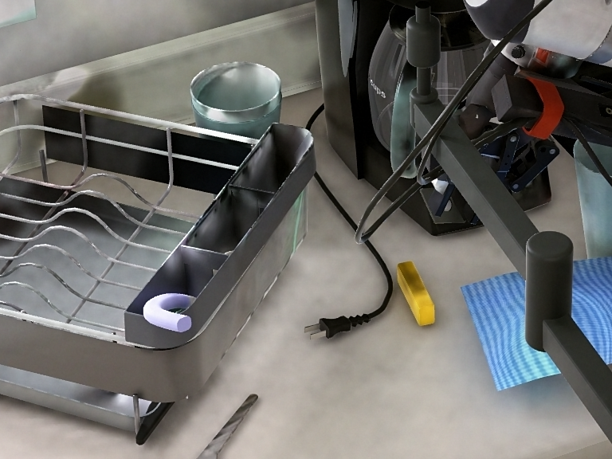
**the flat grey utensil near (224, 434) further than 3 metres from cam**
nope

**Roughly how far is the green cup near (229, 88) from the flat grey utensil near (224, 434) in the actual scene? No need to be exact. Use a full sentence.**
A string stretched from the green cup near (229, 88) to the flat grey utensil near (224, 434) would measure 0.4 metres.

**distance camera the spot at (221, 2)
No need to be exact. Use a full sentence.**
The distance from the camera to the spot at (221, 2) is 2.7 metres.

**Say which is nearer to the lens: the curved lavender utensil near (158, 304) or the green cup near (229, 88). Use a full sentence.**
Of the curved lavender utensil near (158, 304) and the green cup near (229, 88), nearest the camera position is the curved lavender utensil.

**Where along the depth axis is the dish rack near (166, 152), counting from the camera? No need to be exact. Use a full sentence.**
In this image, the depth of the dish rack near (166, 152) is roughly 2.6 metres.

**Camera-to-spot at (119, 207) range? No need to be exact. Answer in a sentence.**
The distance from the camera to the spot at (119, 207) comes out to 2.5 metres.

**Tell me the distance from the viewpoint to the spot at (547, 169). No need to be exact. Use a full sentence.**
The camera sees the spot at (547, 169) at a depth of 2.7 metres.

**What's the range from the camera to the spot at (54, 401)? No need to be exact. Use a full sentence.**
The camera sees the spot at (54, 401) at a depth of 2.4 metres.

